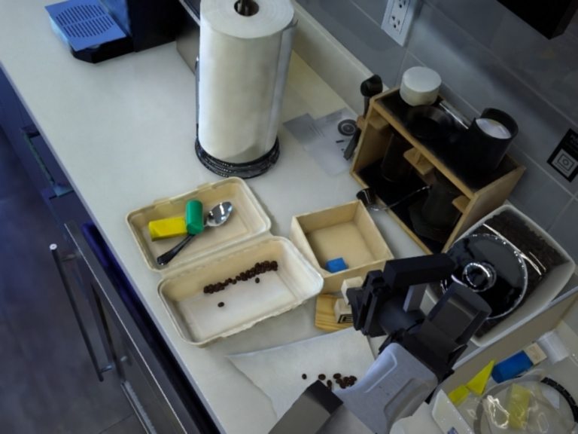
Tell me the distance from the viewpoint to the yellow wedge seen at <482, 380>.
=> 90.1 centimetres
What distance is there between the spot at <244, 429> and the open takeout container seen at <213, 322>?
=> 16.9 centimetres
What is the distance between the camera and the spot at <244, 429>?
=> 85.7 centimetres
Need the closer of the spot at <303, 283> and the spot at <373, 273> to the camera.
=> The spot at <373, 273>
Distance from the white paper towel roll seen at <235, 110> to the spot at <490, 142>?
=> 41.2 centimetres
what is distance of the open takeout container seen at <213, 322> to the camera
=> 93.1 centimetres
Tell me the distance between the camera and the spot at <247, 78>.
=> 95.0 centimetres
